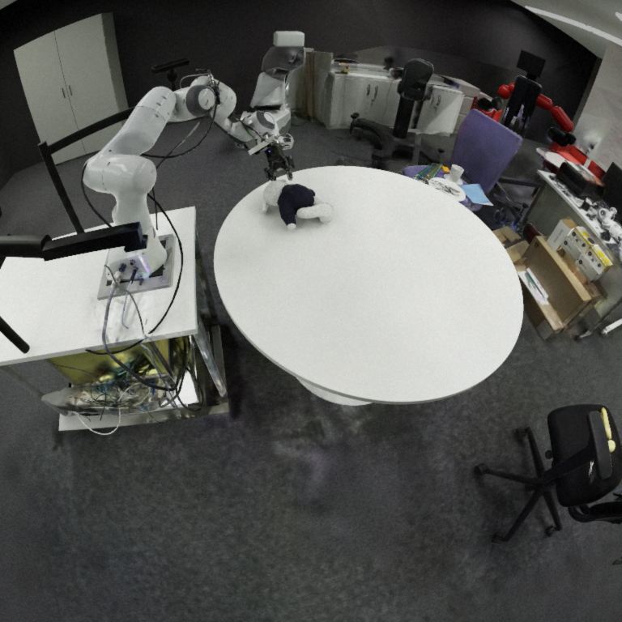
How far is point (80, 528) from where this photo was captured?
0.983m

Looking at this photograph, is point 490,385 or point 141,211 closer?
point 141,211

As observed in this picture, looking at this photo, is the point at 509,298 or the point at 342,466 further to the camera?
the point at 342,466

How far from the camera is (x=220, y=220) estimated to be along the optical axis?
2.288 meters

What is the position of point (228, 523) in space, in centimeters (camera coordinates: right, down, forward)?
(-35.7, 92.3, 113.4)

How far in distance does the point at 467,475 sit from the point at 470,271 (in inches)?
39.56

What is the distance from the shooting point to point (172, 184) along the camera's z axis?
2602mm

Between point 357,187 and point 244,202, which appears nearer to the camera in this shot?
point 244,202

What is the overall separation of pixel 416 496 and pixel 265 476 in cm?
70.8

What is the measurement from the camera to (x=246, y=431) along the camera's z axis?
1.399 m

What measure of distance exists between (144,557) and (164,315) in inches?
45.22

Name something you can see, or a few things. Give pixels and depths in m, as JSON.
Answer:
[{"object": "purple chair", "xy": [480, 141], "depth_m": 1.720}, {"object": "black office chair", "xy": [583, 425], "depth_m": 0.920}, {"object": "white box", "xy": [595, 256], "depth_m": 1.469}, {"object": "white stuffed toy", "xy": [289, 196], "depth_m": 1.087}]

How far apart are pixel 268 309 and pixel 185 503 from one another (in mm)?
995

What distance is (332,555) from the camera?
1.081 meters

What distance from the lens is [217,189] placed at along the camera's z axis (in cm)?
254.6

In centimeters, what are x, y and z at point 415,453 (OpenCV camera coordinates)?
(50.4, 69.2, 137.5)

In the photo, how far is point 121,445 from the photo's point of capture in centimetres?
127.6

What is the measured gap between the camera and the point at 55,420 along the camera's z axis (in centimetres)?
128.1
